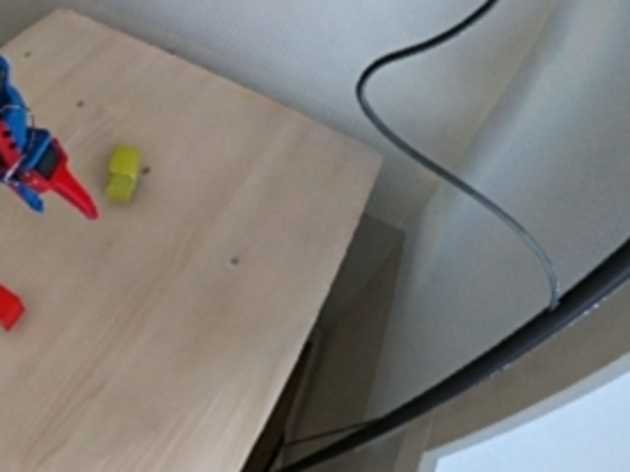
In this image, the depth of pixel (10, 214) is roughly 50.6 centimeters.
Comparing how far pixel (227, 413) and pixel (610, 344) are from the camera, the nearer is pixel (610, 344).
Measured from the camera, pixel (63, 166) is 40.7 centimeters away.
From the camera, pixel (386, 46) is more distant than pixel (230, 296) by 12.6 centimeters.
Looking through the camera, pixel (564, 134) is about 45.1 centimeters away.
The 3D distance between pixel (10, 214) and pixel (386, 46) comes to 52.9 centimeters.
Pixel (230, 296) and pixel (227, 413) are 12.8 centimeters apart.
